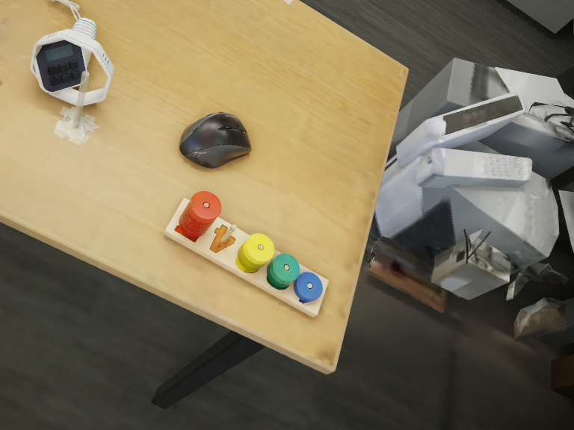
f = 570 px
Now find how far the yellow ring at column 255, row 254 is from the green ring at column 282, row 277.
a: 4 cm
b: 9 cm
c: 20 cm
a: 4 cm
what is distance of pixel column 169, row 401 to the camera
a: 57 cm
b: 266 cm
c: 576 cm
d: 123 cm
d: 123 cm
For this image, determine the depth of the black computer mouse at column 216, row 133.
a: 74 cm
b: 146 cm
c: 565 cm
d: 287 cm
a: 74 cm
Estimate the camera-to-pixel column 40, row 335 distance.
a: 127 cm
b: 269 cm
a: 127 cm
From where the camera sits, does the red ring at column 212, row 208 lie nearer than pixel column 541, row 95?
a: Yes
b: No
a: Yes
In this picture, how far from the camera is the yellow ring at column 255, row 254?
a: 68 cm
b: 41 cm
a: 68 cm
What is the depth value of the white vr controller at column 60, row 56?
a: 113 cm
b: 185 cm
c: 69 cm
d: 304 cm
c: 69 cm
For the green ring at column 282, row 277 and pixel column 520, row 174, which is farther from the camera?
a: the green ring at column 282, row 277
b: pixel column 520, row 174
b: pixel column 520, row 174
